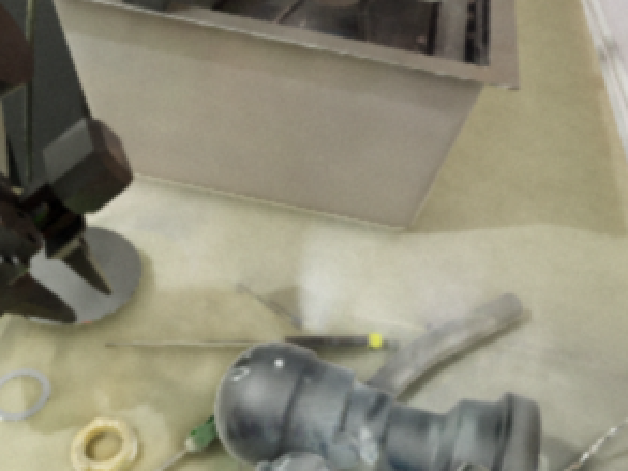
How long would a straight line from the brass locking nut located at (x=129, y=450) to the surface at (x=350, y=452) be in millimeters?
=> About 165 mm
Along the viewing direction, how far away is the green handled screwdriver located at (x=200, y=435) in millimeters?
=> About 484 mm
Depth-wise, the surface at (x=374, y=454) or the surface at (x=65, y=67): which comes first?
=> The surface at (x=374, y=454)
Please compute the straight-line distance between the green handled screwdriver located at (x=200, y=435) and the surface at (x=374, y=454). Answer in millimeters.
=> About 135 mm
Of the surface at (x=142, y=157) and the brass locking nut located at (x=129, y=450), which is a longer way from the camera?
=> The surface at (x=142, y=157)
